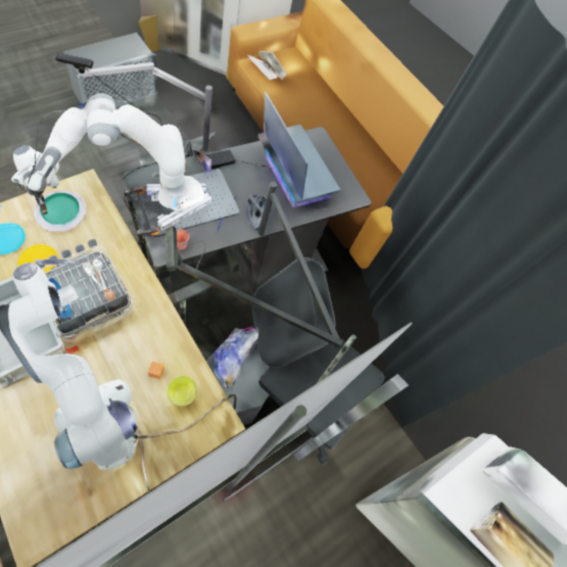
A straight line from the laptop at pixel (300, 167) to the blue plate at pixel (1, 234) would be 5 feet long.
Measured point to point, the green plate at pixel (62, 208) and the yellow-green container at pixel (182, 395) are 4 feet apart.
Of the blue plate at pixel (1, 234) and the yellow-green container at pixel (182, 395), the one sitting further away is the blue plate.
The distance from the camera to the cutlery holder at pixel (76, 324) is 7 feet.
